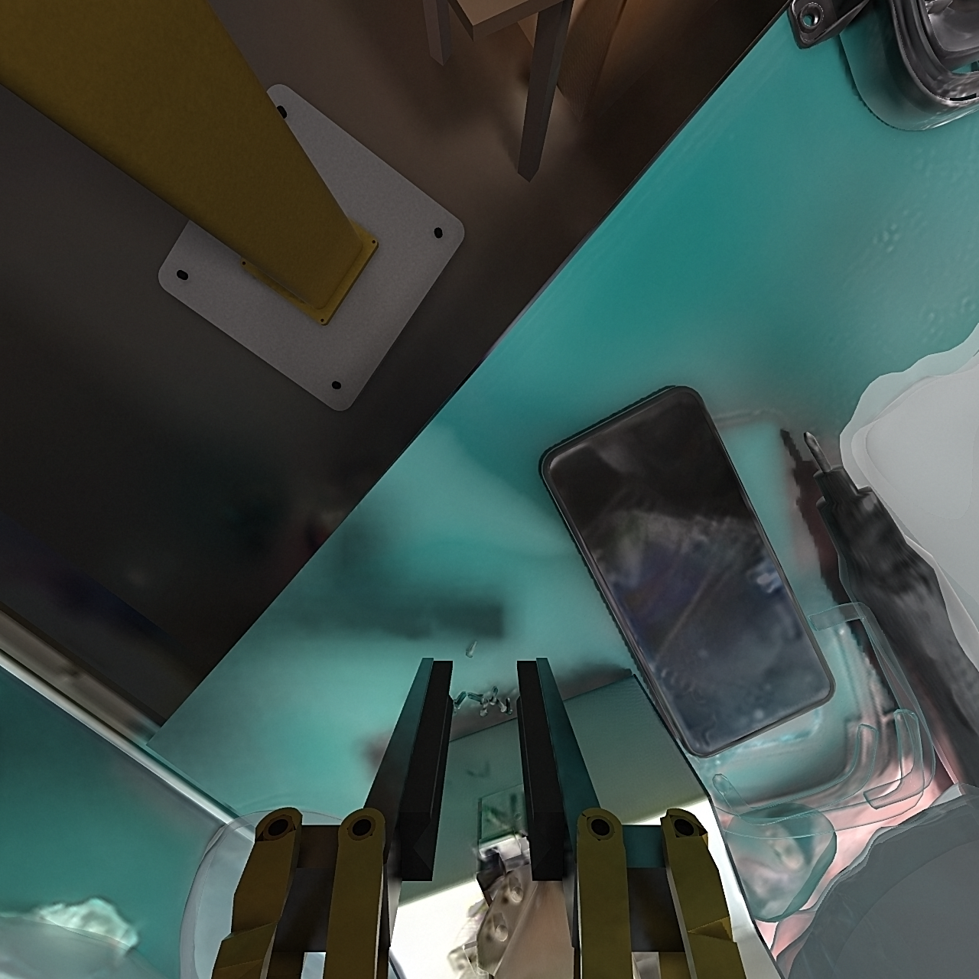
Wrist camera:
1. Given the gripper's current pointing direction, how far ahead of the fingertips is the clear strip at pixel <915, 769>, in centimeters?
About 2.8 centimeters along the axis.
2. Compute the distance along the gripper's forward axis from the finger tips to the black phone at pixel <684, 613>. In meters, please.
Looks like 0.039 meters.
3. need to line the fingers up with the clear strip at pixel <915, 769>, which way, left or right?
Should be right.
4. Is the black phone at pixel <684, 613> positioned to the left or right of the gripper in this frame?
From what I can see, right.
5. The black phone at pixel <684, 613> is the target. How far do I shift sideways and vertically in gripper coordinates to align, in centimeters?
The gripper should go 9.4 centimeters to the right and 1.1 centimeters up.
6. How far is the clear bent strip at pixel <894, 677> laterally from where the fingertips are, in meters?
It's 0.191 meters to the right.
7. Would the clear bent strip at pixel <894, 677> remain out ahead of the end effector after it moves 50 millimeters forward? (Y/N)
N.
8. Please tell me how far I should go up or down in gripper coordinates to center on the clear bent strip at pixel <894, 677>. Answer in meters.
The TCP, moving up or down in the gripper frame to center on the clear bent strip at pixel <894, 677>, needs to go 0.016 meters down.
